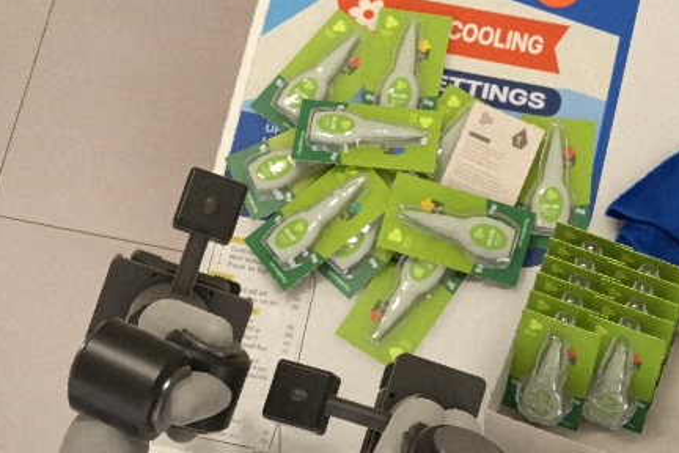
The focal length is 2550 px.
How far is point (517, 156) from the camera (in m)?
2.027
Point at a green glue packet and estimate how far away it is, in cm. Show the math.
Location: (459, 230)
Edges: (386, 208), (526, 250)
Size in the image = √((526 - 386)² + (250 - 208)²) = 146 px
Real size ≈ 11.4 cm
Distance from the camera = focal length × real size / size in the image = 2550 × 11.4 / 146 = 199.1 cm
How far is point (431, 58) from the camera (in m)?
2.082
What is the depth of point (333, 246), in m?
1.987
